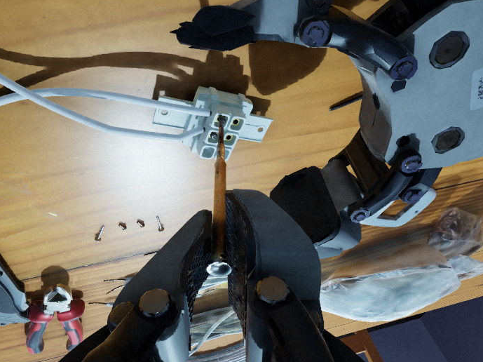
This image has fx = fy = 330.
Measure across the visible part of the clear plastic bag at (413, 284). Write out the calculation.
Actual size ≈ 7.9 cm
Edge pixels: (395, 251), (425, 306)
Size in pixels = √((425 - 395)² + (306 - 251)²) = 63 px
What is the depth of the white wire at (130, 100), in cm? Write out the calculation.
Actual size ≈ 9.4 cm
Edge pixels: (35, 89), (210, 110)
Size in pixels = √((210 - 35)² + (110 - 89)²) = 176 px
Depth = focal length · actual size / size in pixels = 330 · 9.4 / 176 = 17.6 cm
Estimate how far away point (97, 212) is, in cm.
26.1
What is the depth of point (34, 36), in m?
0.160
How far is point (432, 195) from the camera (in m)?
0.352
